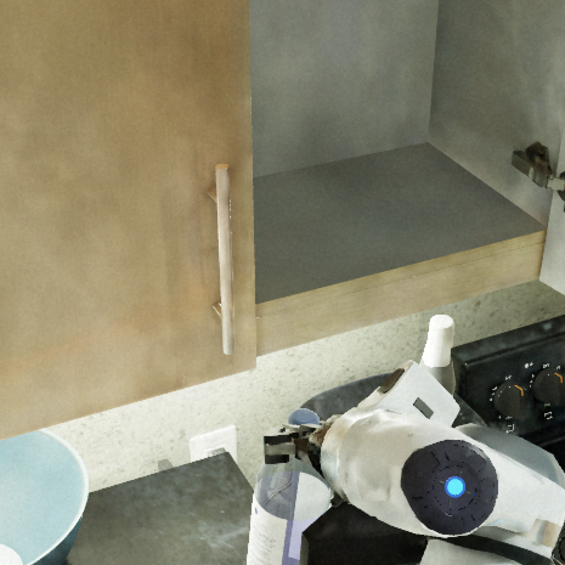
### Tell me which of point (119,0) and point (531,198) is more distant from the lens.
point (531,198)

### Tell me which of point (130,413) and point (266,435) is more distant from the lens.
point (130,413)

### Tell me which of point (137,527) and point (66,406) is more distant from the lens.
point (137,527)

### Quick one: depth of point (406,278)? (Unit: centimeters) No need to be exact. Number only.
123

